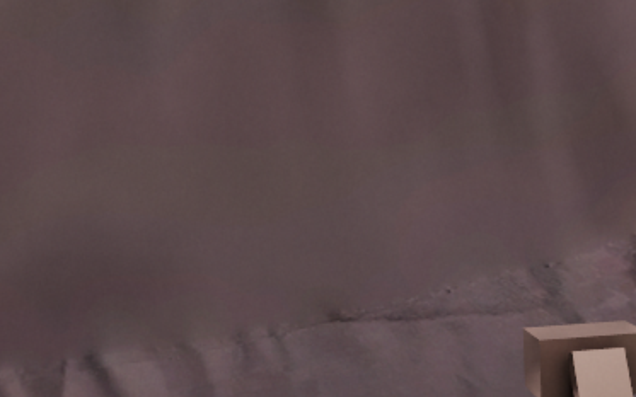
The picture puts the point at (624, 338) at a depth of 30cm.
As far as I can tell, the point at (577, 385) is 29cm from the camera.
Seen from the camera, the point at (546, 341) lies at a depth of 30cm.
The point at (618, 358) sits 29cm from the camera.
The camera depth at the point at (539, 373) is 30cm.
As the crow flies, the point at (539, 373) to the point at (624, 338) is 4cm.
